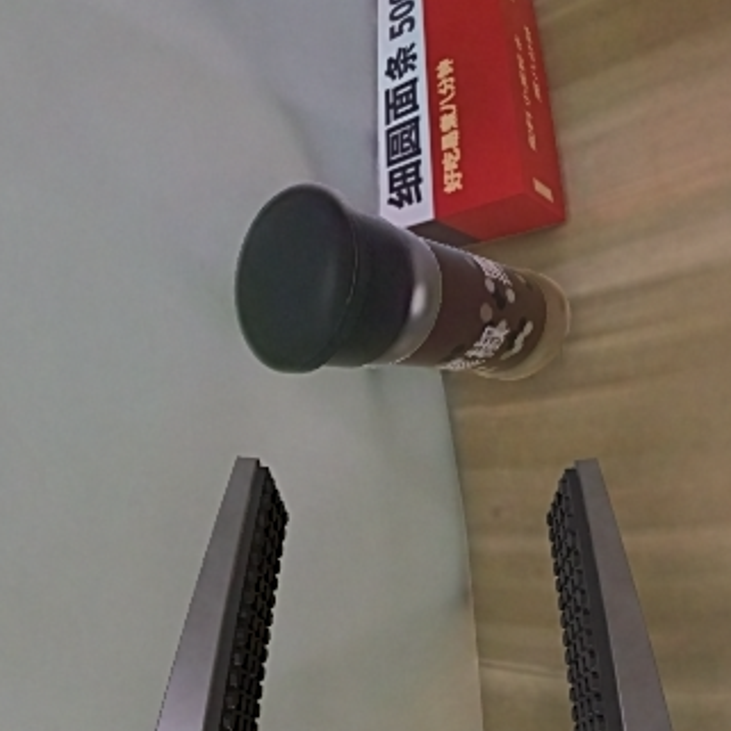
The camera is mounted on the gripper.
* **nearer item, the spice jar at (490, 317) vs the red pasta box at (447, 74):** The spice jar
* **closer to viewer the spot at pixel (431, 96) vs the spot at pixel (67, 390):** The spot at pixel (67, 390)
* **estimated depth of the spot at pixel (593, 538):** 0.09 m
* **depth of the spot at pixel (442, 666):** 0.19 m
